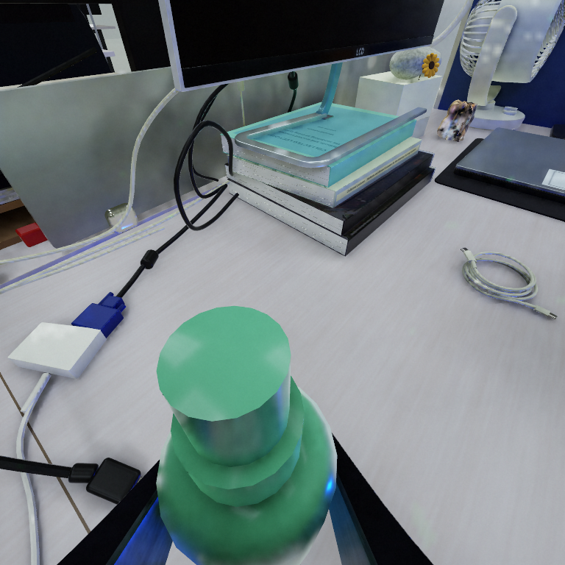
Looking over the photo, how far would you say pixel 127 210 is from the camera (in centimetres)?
37.7

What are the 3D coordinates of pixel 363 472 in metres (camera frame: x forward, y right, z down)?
(0.200, 0.056, 0.131)

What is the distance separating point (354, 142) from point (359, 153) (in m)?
0.016

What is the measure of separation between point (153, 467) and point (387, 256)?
34.6 centimetres

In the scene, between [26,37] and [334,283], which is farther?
[26,37]

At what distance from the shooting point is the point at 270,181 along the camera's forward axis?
0.405 meters

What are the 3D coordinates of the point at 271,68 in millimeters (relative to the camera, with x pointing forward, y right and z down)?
(271, -10, -201)

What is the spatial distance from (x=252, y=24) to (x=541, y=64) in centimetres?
81.8

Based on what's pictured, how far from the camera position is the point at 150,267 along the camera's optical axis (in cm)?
33.9

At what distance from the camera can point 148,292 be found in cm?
32.3

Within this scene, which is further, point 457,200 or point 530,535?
point 457,200

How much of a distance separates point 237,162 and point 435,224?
0.305 meters

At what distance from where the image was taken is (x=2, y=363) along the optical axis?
10.17 inches

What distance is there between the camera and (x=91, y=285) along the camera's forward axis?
0.331 m

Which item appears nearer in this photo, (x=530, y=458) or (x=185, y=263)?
(x=530, y=458)

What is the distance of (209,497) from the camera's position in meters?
0.063

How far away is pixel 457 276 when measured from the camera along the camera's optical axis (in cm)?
34.5
